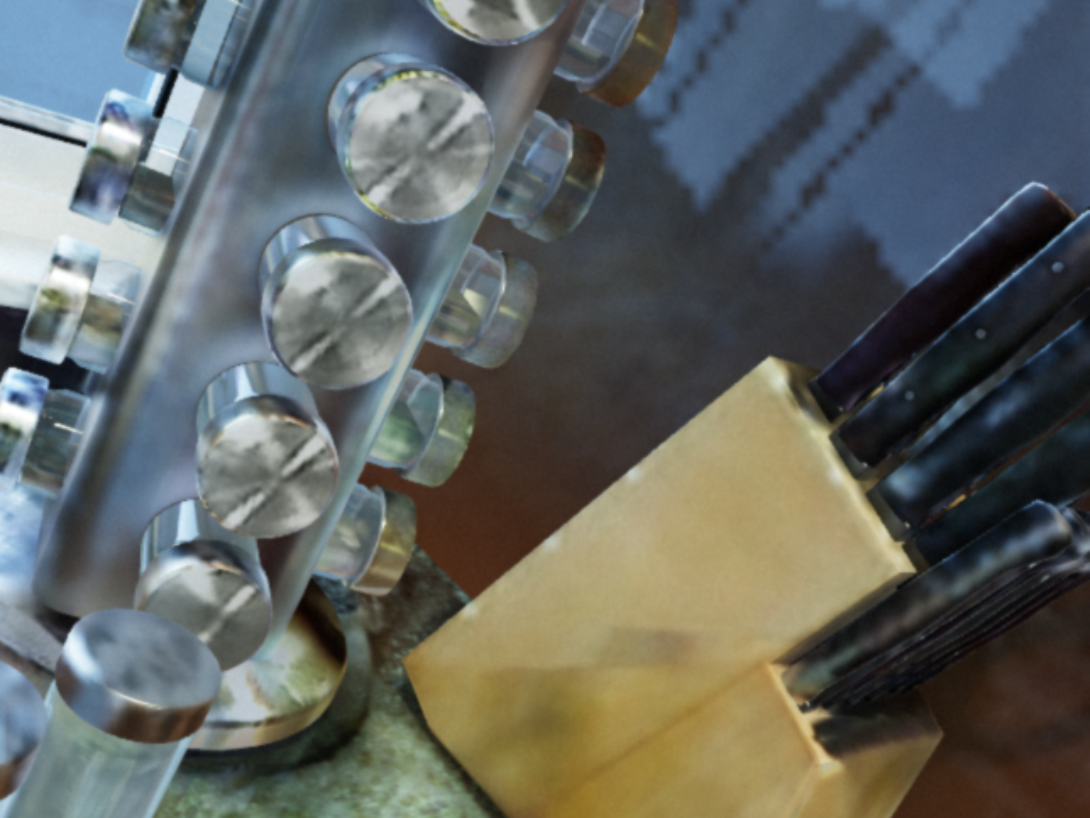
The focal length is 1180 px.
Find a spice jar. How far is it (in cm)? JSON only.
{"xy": [151, 165], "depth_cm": 41.1}
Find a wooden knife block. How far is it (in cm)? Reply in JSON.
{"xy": [600, 686], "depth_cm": 45.8}
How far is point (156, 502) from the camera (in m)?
0.431
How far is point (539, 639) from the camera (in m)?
0.481
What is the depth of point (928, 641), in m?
0.397
